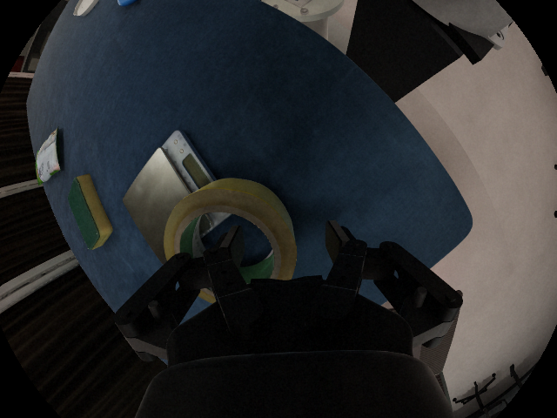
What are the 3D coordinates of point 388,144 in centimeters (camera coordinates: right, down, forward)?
(9.5, -5.6, 15.5)

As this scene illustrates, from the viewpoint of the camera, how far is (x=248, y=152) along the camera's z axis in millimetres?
181

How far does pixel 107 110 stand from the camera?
0.665 feet

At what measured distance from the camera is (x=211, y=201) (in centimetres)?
13.4

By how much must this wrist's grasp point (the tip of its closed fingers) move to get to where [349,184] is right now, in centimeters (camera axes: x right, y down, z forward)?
(5.7, -4.1, 1.9)

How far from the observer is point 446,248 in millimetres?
164

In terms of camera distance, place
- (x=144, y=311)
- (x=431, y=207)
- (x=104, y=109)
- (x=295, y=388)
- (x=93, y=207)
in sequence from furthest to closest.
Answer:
(x=93, y=207) → (x=104, y=109) → (x=431, y=207) → (x=144, y=311) → (x=295, y=388)

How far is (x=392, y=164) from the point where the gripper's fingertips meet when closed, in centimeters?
11.2

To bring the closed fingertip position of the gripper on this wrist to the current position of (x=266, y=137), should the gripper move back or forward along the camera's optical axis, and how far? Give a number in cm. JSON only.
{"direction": "forward", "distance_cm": 2.3}

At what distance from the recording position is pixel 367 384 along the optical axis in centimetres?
1.9

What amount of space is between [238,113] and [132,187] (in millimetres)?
148

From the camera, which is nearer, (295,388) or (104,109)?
(295,388)

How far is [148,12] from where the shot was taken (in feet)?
0.51

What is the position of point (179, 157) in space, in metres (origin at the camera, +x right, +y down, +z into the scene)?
(-0.098, -0.051, 0.185)

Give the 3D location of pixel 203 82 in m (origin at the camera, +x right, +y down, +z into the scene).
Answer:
(-0.075, -0.127, 0.172)

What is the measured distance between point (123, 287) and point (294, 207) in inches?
13.34

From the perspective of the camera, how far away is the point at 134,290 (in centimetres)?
27.2

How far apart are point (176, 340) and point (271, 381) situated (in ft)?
0.16

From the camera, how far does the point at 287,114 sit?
0.17m

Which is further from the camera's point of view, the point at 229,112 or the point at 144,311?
the point at 229,112

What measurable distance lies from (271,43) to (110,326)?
2.144 ft

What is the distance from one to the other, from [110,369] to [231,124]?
0.58 meters

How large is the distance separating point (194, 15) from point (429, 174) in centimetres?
30.5

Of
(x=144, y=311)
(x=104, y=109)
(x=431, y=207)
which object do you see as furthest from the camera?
(x=104, y=109)

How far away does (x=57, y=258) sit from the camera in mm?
324

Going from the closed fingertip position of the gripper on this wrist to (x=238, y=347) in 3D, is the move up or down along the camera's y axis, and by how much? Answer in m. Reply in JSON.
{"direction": "down", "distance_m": 0.021}
